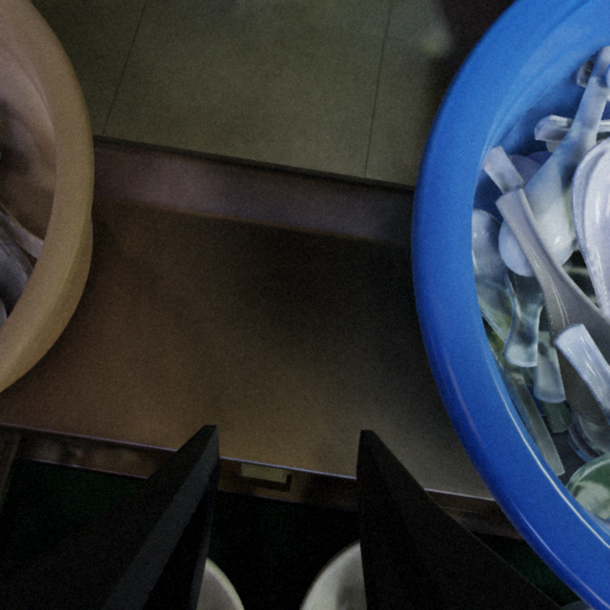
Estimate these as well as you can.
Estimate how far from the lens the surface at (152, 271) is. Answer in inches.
About 11.6 in.

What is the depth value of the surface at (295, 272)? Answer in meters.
About 0.298 m.

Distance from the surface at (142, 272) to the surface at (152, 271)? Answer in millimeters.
About 7 mm.

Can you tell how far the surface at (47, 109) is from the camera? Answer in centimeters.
About 21.7 cm.

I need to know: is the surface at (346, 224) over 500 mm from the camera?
No.

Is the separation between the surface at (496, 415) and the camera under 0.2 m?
Yes.

